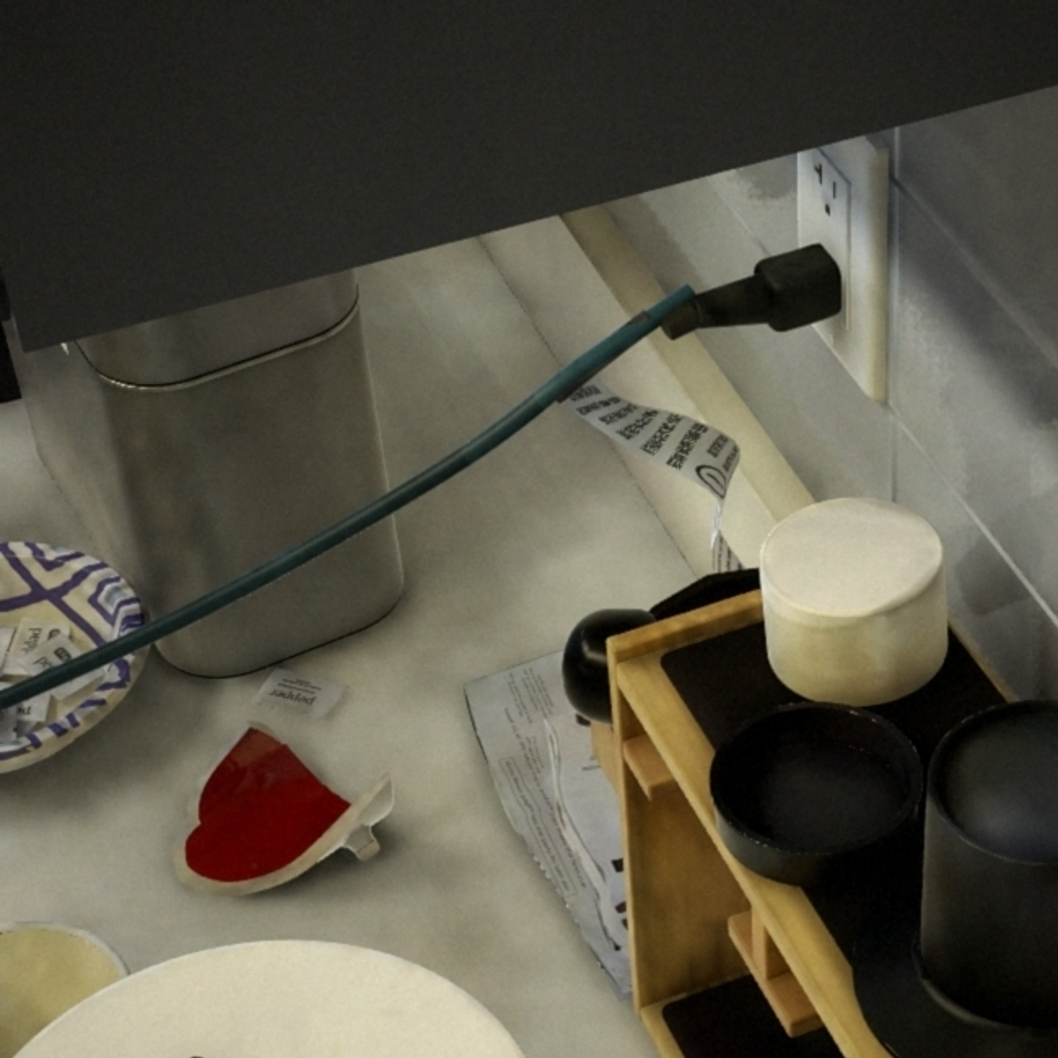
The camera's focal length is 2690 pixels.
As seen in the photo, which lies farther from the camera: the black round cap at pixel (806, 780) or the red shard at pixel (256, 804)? red shard
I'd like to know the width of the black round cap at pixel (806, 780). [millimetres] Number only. 67
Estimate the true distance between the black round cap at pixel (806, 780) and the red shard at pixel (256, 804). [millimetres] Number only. 347
